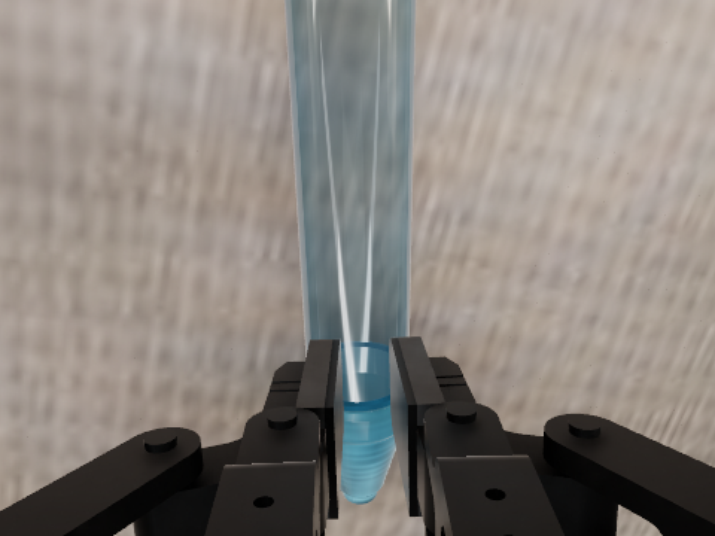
Next, the distance between pixel (267, 439) and pixel (45, 429). (Unit: centimeters)
around 12 cm
Please estimate how far pixel (32, 270) lies from pixel (20, 166). (Unit: centimeters)
around 3 cm
Camera-to-pixel (267, 439) range? (Unit: centimeters)
around 11 cm
